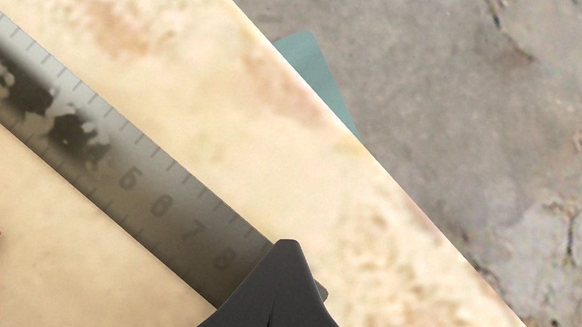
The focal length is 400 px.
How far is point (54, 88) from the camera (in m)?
0.098
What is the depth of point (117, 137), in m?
0.098
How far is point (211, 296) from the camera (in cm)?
9.7
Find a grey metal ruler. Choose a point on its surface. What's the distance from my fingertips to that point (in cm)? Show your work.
Where the fingertips would meet: pixel (288, 261), depth ≈ 9.3 cm
Grey metal ruler: pixel (115, 178), depth ≈ 9.7 cm
Forward = object depth − fingertip depth = 9.7 − 9.3 = 0.4 cm
Right of the fingertips ≈ -4.2 cm
Down from the fingertips ≈ -1.9 cm
Total distance = √(forward² + right² + down²) = √(0.4² + (-4.2)² + (-1.9)²) = 4.6 cm
